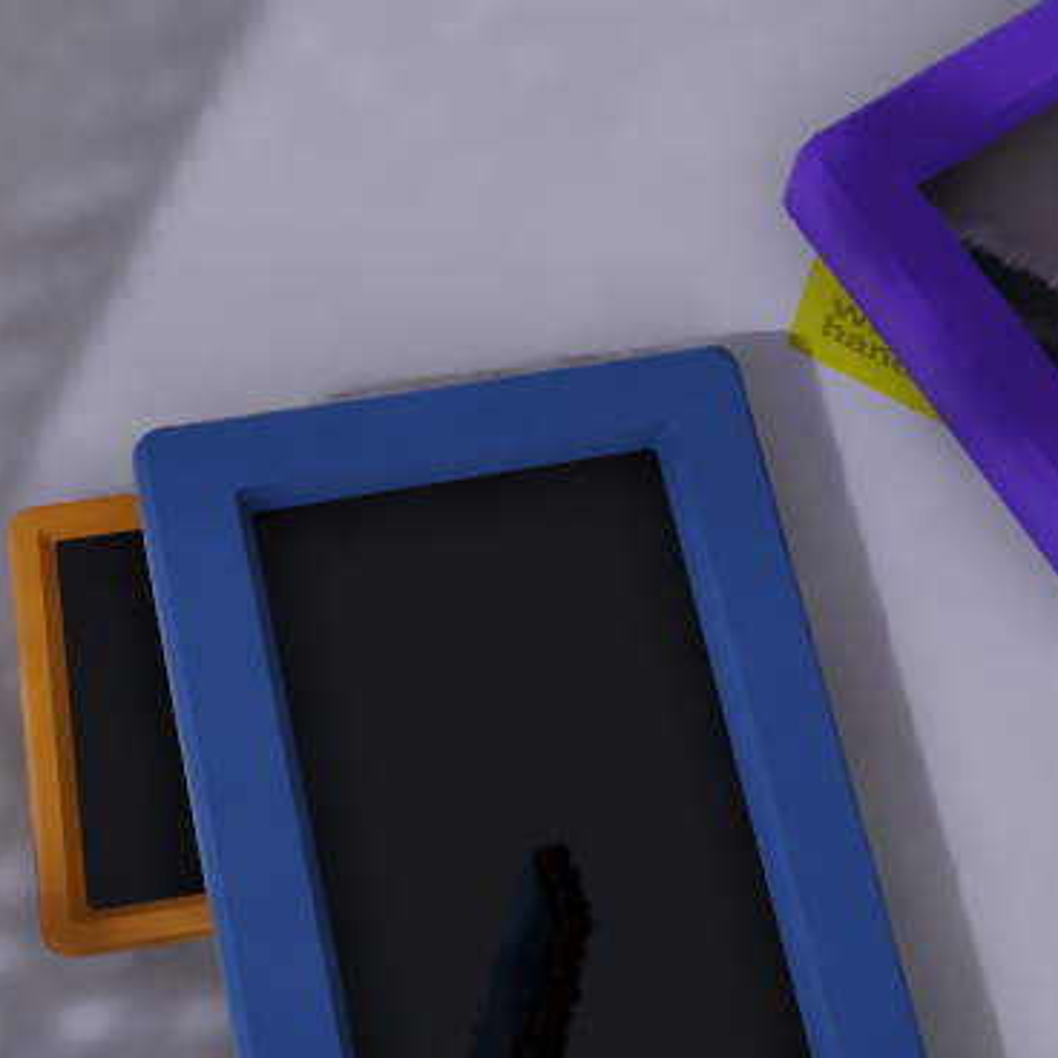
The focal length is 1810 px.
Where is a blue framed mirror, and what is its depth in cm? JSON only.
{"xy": [424, 651], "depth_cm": 20.0}
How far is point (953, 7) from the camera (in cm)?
24.1
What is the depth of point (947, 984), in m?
0.207
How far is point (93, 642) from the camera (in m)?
0.210
